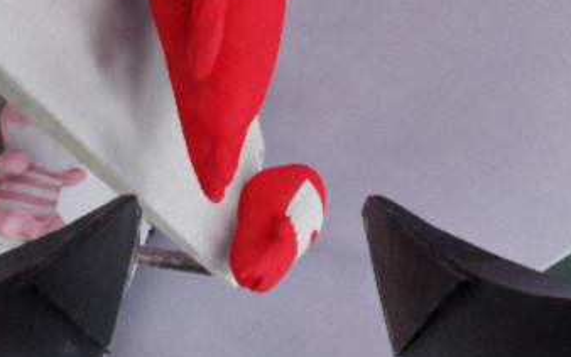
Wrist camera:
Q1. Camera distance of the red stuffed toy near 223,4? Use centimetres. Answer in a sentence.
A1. The red stuffed toy near 223,4 appears at a camera distance of 15.8cm.

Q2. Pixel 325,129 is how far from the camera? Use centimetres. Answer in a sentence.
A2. The camera is separated from pixel 325,129 by 62.4cm.

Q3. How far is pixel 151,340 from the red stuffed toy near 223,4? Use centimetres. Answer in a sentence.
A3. The 3D distance between pixel 151,340 and the red stuffed toy near 223,4 comes to 98.6cm.

